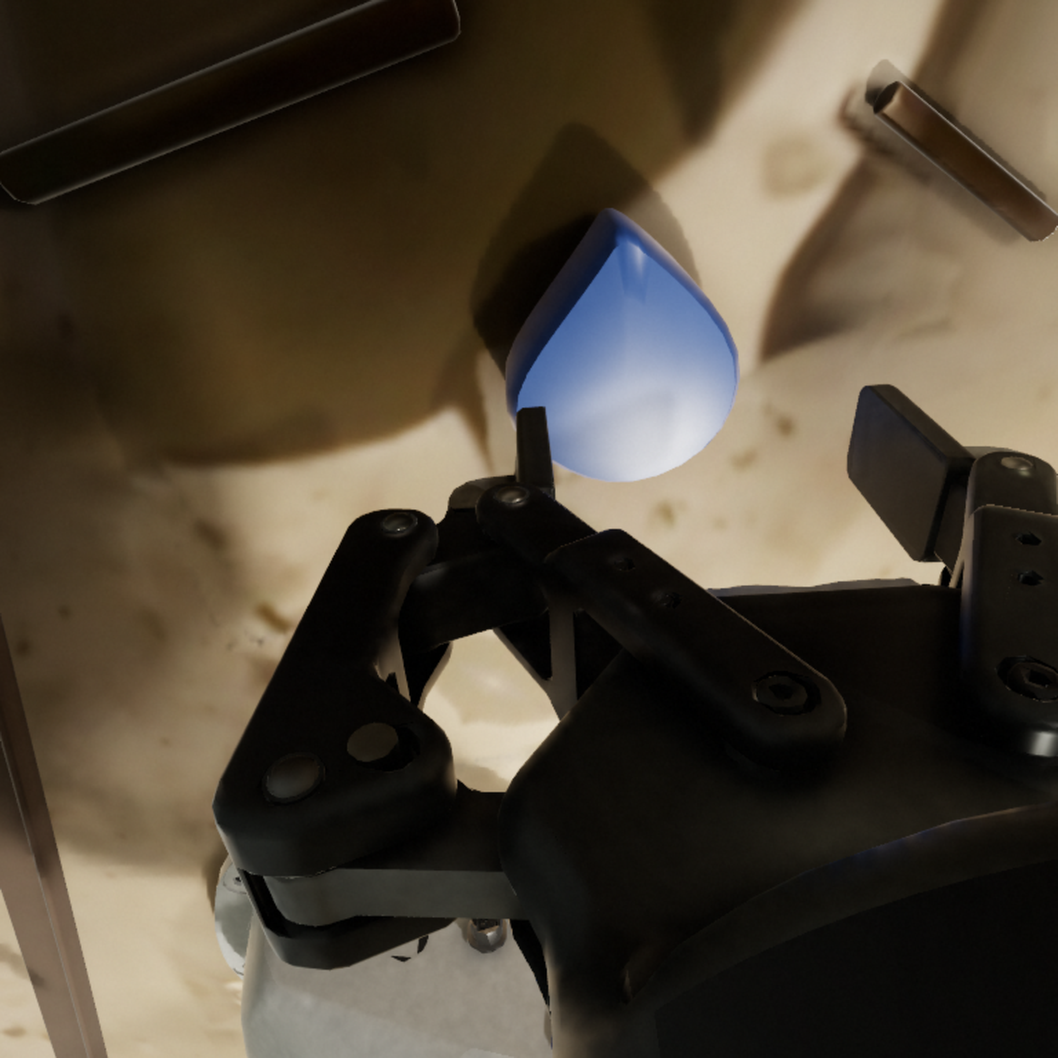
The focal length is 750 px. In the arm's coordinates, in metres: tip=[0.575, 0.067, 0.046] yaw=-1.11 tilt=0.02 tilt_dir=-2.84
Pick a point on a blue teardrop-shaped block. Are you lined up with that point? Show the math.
Blue teardrop-shaped block: at (610, 376)
Spot straight below the gripper: (668, 368)
Error right in the image ~ -0.015 m
Error up in the image ~ 0.000 m
Image right, in the arm's axes = (cos(yaw), sin(yaw)) = (cos(-1.11), sin(-1.11)) = (0.445, -0.896)
Image up, in the arm's axes = (-sin(yaw), cos(yaw)) = (0.896, 0.445)
Move = error right * image right + error up * image up = -0.015 * (0.445, -0.896) + 0.000 * (0.896, 0.445) = (-0.007, 0.013) m
Target = tip + move = (0.575, 0.067) + (-0.007, 0.013) = (0.568, 0.080) m
Length of the move = sqrt((-0.007)**2 + 0.013**2) = 0.015 m
Lined up (within 0.02 m)? 0.015 < 0.02, so yes
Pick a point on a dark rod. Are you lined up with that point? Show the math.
Dark rod: at (276, 66)
Spot straight below the gripper: (668, 368)
Error right in the image ~ -0.091 m
Error up in the image ~ 0.074 m
Image right, in the arm's axes = (cos(yaw), sin(yaw)) = (cos(-1.11), sin(-1.11)) = (0.445, -0.896)
Image up, in the arm's axes = (-sin(yaw), cos(yaw)) = (0.896, 0.445)
Move = error right * image right + error up * image up = -0.091 * (0.445, -0.896) + 0.074 * (0.896, 0.445) = (0.026, 0.114) m
Target = tip + move = (0.575, 0.067) + (0.026, 0.114) = (0.601, 0.181) m
Length of the move = sqrt(0.026**2 + 0.114**2) = 0.117 m
Lined up (within 0.02 m)? 0.117 >= 0.02, so no
